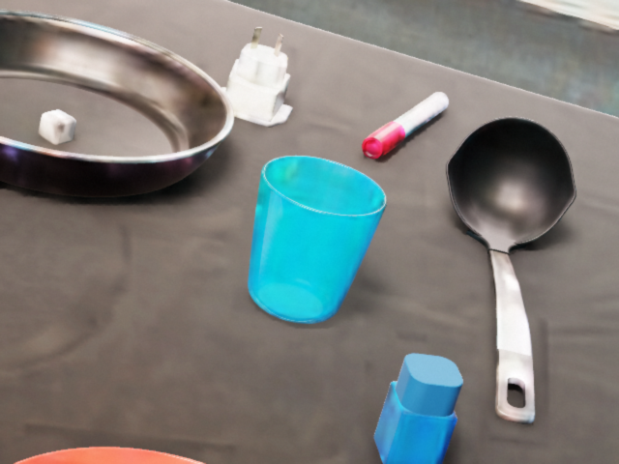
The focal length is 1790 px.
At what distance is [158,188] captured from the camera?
3.797ft

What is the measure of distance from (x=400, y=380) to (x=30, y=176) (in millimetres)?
299

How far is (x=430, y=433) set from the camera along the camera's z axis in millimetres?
940

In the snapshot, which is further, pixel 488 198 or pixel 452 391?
pixel 488 198

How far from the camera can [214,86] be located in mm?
1250

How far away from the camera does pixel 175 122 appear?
1.264m

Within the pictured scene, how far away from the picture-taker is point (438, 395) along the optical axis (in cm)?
93.0

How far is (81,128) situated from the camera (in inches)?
48.20

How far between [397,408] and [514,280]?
0.802ft

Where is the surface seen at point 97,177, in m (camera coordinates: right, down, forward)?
(-0.132, -0.034, 1.112)

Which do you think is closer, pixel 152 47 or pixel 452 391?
pixel 452 391

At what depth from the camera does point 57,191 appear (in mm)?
1123

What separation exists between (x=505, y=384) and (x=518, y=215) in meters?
0.242

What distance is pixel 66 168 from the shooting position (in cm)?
110.2

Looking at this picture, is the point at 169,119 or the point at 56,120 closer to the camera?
the point at 56,120

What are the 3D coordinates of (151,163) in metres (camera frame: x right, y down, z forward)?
(-0.099, -0.043, 1.122)

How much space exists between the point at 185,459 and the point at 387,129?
503mm
